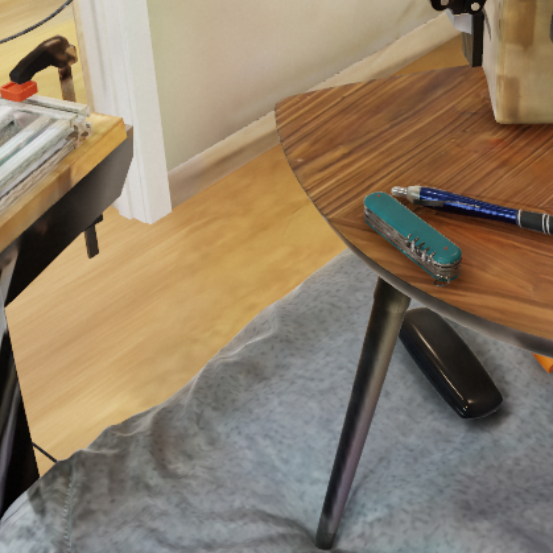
(1) distance from camera to the teal pocket knife near 426,242?
Solution: 2.3 ft.
(2) distance from camera to the black case near 420,333?
Solution: 4.4 ft.
(3) distance from camera to pixel 64,214?
Solution: 4.3 ft.
